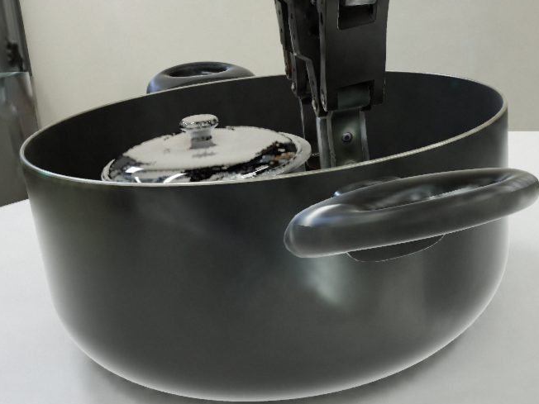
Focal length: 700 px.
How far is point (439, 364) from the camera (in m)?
0.314
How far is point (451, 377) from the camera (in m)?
0.304
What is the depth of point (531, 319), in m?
0.346
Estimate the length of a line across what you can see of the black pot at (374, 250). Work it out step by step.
Actual size ≈ 20.9 cm
Edge pixels: (34, 222), (509, 244)
Size in pixels = sqrt((509 - 34)^2 + (244 - 222)^2) = 476 px
